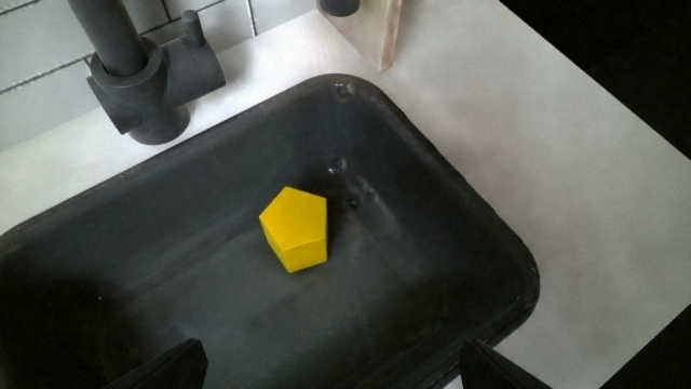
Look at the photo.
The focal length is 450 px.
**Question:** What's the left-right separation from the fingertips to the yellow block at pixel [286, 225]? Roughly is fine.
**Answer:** 3 cm left, more or less.

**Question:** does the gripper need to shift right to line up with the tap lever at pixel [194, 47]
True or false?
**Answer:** false

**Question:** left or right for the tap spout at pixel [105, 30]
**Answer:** The tap spout at pixel [105, 30]? left.

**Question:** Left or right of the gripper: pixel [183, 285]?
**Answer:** Left, I think.

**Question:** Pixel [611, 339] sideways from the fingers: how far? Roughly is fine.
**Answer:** It's 13 cm right.

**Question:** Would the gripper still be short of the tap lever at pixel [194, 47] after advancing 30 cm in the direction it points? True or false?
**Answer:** false

